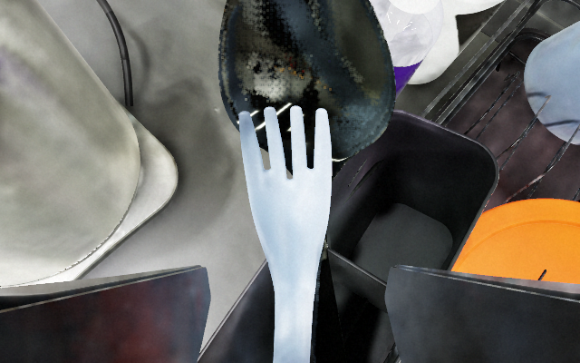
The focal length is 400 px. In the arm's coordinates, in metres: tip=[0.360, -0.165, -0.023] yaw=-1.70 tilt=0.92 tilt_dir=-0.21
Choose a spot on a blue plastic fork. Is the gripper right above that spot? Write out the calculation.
Blue plastic fork: at (287, 229)
Where the gripper would land: (278, 295)
Error right in the image ≈ 0.002 m
Error up in the image ≈ 0.022 m
Image right, in the arm's axes = (cos(yaw), sin(yaw)) = (cos(-1.70), sin(-1.70)) = (-0.129, -0.992)
Image up, in the arm's axes = (-sin(yaw), cos(yaw)) = (0.992, -0.129)
Move = error right · image right + error up · image up = 0.002 · (-0.129, -0.992) + 0.022 · (0.992, -0.129) = (0.022, -0.005) m
New position = tip + move = (0.360, -0.165) + (0.022, -0.005) = (0.382, -0.170) m
Distance to move = √(0.022² + (-0.005)²) = 0.023 m
Lined up (within 0.02 m)? 0.023 ≥ 0.02, so no
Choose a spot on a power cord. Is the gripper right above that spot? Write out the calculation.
Power cord: at (107, 6)
Where the gripper would land: (278, 295)
Error right in the image ≈ -0.122 m
Error up in the image ≈ 0.213 m
Image right, in the arm's axes = (cos(yaw), sin(yaw)) = (cos(-1.70), sin(-1.70)) = (-0.129, -0.992)
Image up, in the arm's axes = (-sin(yaw), cos(yaw)) = (0.992, -0.129)
Move = error right · image right + error up · image up = -0.122 · (-0.129, -0.992) + 0.213 · (0.992, -0.129) = (0.227, 0.094) m
New position = tip + move = (0.360, -0.165) + (0.227, 0.094) = (0.587, -0.071) m
Distance to move = √(0.227² + 0.094²) = 0.246 m
Lined up (within 0.02 m)? 0.246 ≥ 0.02, so no
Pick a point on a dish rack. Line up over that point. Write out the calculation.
Dish rack: at (497, 61)
Where the gripper would land: (278, 295)
Error right in the image ≈ 0.183 m
Error up in the image ≈ 0.190 m
Image right, in the arm's axes = (cos(yaw), sin(yaw)) = (cos(-1.70), sin(-1.70)) = (-0.129, -0.992)
Image up, in the arm's axes = (-sin(yaw), cos(yaw)) = (0.992, -0.129)
Move = error right · image right + error up · image up = 0.183 · (-0.129, -0.992) + 0.190 · (0.992, -0.129) = (0.165, -0.206) m
New position = tip + move = (0.360, -0.165) + (0.165, -0.206) = (0.525, -0.371) m
Distance to move = √(0.165² + (-0.206)²) = 0.264 m
Lined up already (within 0.02 m)? 0.264 ≥ 0.02, so no
